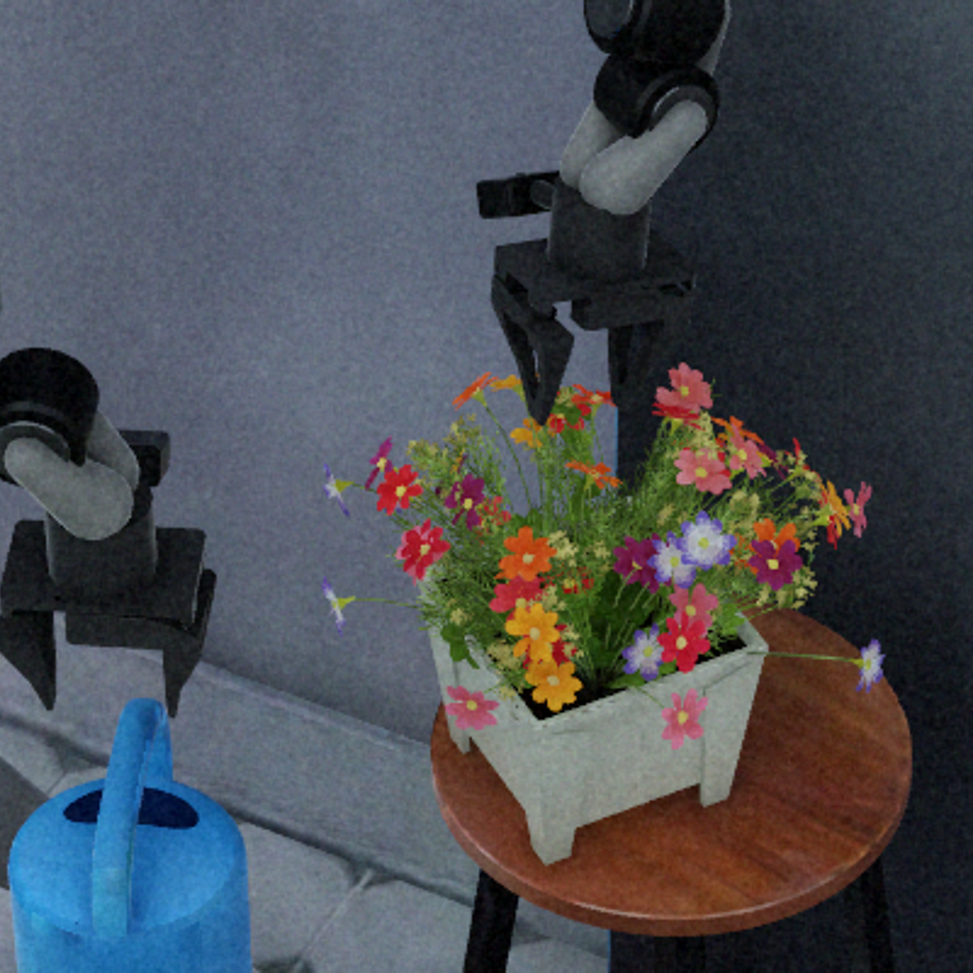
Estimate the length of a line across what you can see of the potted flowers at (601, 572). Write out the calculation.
Real size ≈ 25.5 cm
Edge pixels: (441, 693), (770, 447)
Size in pixels = √((770 − 441)² + (693 − 447)²) = 411 px
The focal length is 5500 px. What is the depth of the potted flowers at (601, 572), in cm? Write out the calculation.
Depth = focal length × real size / size in pixels = 5500 × 25.5 / 411 = 341.2 cm
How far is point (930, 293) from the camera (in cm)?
341.0
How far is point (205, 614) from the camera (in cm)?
288.3
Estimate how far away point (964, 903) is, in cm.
372.8
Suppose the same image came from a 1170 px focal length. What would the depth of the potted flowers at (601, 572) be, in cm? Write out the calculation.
Depth = focal length × real size / size in pixels = 1170 × 25.5 / 411 = 72.6 cm
